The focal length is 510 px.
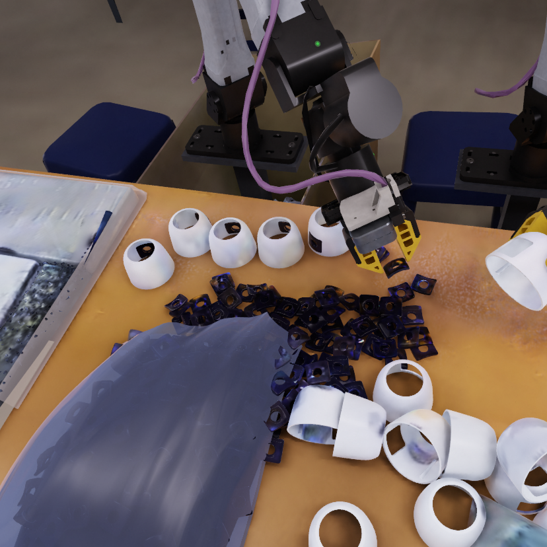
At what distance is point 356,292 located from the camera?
0.677 metres

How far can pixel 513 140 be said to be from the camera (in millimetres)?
1213

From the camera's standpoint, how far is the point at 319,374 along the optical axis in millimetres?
607

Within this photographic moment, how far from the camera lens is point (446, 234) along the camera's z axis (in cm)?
71.3

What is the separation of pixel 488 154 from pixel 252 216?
37.5cm

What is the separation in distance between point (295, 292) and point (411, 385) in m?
0.197

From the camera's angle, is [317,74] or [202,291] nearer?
[317,74]

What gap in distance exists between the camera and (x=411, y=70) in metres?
2.212

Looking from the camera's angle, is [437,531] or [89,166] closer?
[437,531]

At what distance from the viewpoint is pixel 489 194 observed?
1143 millimetres

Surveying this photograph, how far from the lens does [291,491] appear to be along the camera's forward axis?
53.6cm

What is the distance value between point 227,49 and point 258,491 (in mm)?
565

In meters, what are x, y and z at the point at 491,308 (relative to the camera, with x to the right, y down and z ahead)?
(0.274, 0.044, 0.630)

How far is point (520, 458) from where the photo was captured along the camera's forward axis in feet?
1.407

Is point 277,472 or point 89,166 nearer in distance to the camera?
point 277,472

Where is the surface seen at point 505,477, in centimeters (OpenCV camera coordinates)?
(21.8, 19.2, 47.1)

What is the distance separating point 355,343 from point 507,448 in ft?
0.709

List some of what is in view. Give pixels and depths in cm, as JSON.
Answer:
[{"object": "white housing", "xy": [184, 246], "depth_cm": 74.6}]
